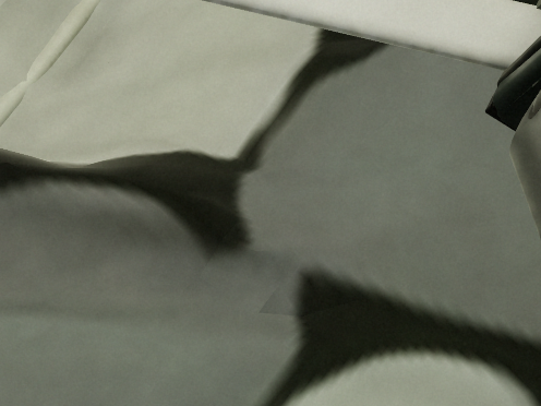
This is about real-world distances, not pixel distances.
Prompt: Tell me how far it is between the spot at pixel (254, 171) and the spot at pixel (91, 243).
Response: Roughly 45 mm.

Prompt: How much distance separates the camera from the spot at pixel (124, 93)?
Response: Depth: 773 mm.

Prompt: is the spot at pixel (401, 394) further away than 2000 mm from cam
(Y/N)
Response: N

